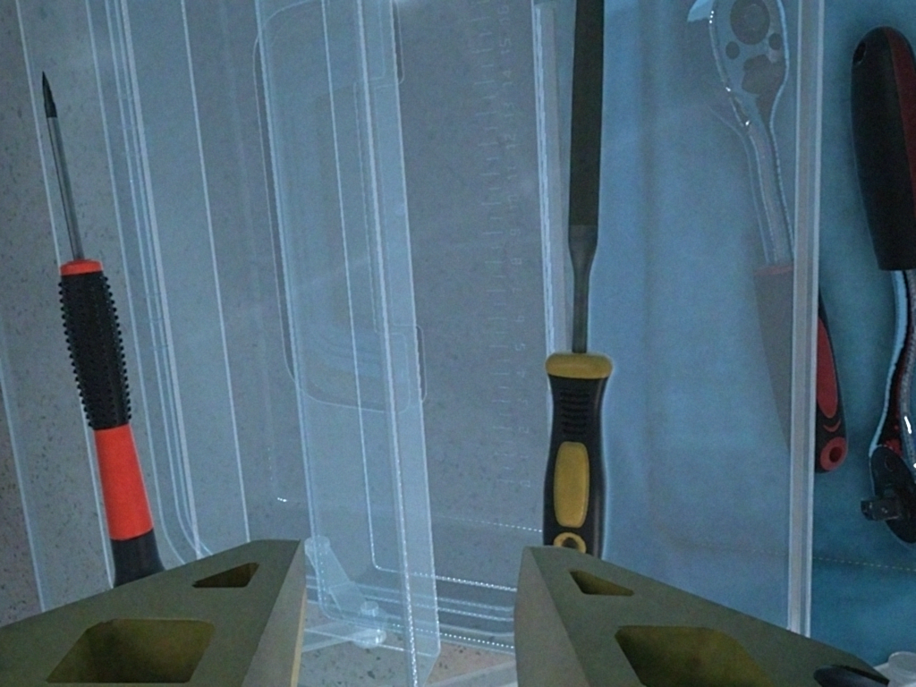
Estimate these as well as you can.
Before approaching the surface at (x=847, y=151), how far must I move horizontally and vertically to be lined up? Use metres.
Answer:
right 0.130 metres; up 0.006 metres
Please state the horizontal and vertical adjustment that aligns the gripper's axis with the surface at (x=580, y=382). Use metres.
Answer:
right 0.040 metres; down 0.033 metres
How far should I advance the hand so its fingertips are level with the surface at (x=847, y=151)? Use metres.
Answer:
0.161 metres
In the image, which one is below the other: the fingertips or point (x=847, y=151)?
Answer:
the fingertips
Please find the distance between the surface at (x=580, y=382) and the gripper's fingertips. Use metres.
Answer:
0.108 metres
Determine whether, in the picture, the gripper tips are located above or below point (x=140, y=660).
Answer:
above
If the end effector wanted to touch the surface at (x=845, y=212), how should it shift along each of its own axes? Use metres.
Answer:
right 0.131 metres; down 0.011 metres; forward 0.156 metres
